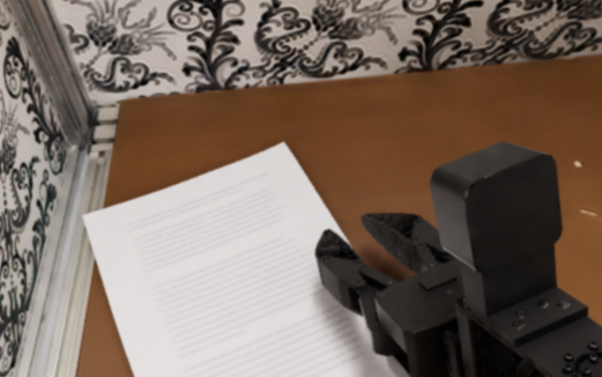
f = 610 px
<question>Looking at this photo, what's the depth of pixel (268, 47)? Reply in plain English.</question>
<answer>The camera depth at pixel (268, 47) is 65.9 centimeters.</answer>
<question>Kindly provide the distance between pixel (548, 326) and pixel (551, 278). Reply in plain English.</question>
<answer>The distance separating pixel (548, 326) and pixel (551, 278) is roughly 2.8 centimeters.</answer>
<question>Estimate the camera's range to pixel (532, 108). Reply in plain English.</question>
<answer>From the viewpoint of this photo, pixel (532, 108) is 64.9 centimeters away.</answer>
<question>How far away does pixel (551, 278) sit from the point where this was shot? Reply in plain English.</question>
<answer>Relative to the camera, pixel (551, 278) sits at a depth of 30.2 centimeters.</answer>
